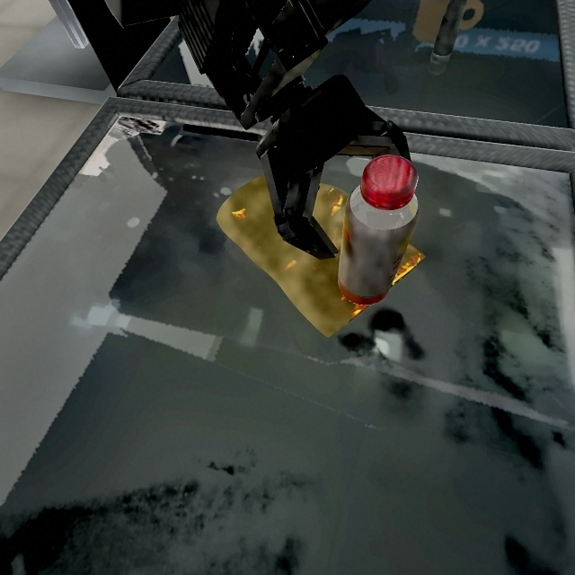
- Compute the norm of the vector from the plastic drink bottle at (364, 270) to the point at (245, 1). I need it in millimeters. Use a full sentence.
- The segment joining the plastic drink bottle at (364, 270) and the point at (245, 1) has a length of 224 mm.
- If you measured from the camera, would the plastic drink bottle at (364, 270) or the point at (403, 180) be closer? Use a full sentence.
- Of the plastic drink bottle at (364, 270) and the point at (403, 180), the shallower in depth is the point at (403, 180).
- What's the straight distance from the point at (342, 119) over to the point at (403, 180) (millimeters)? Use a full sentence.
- Going straight from the point at (342, 119) to the point at (403, 180) covers 71 mm.
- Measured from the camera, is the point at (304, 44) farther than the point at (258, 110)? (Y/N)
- N
